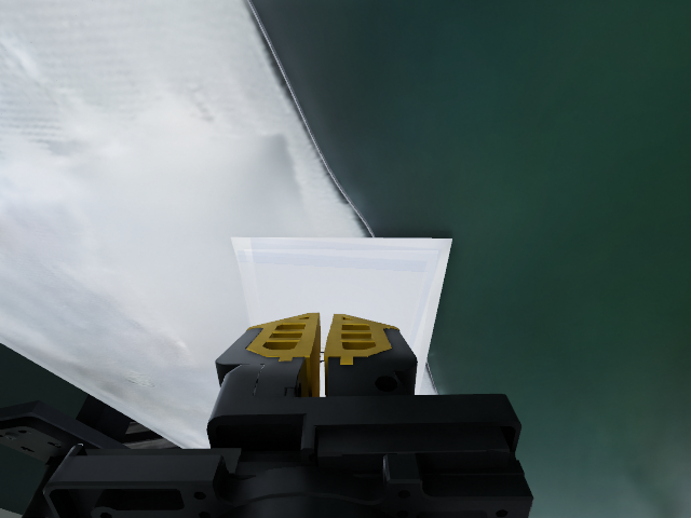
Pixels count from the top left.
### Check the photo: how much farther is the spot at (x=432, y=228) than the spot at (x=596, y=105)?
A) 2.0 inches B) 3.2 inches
A

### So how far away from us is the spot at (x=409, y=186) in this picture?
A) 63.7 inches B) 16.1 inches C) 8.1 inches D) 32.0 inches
C

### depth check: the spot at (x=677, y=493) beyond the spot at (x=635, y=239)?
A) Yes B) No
A

